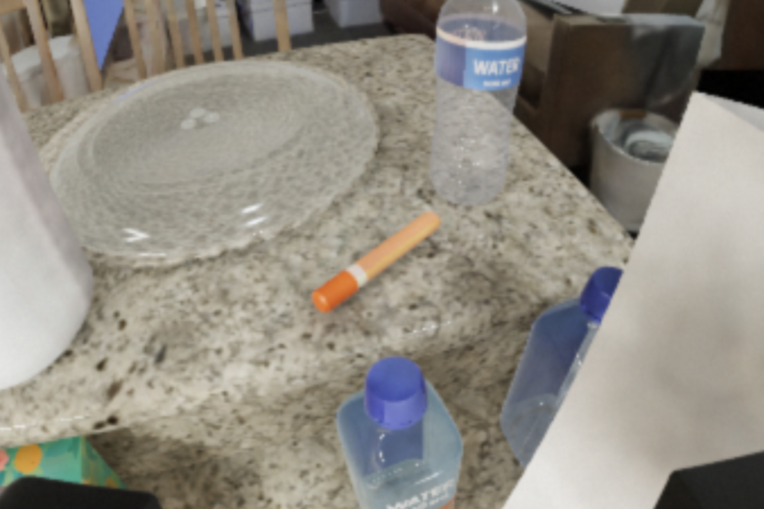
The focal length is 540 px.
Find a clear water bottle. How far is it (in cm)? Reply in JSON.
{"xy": [487, 35], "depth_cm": 32.6}
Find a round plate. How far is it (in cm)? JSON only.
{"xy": [177, 188], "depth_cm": 40.3}
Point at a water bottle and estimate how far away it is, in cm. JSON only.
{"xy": [412, 496], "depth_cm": 27.5}
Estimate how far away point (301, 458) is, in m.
0.398
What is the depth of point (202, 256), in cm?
38.8
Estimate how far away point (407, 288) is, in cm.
37.0
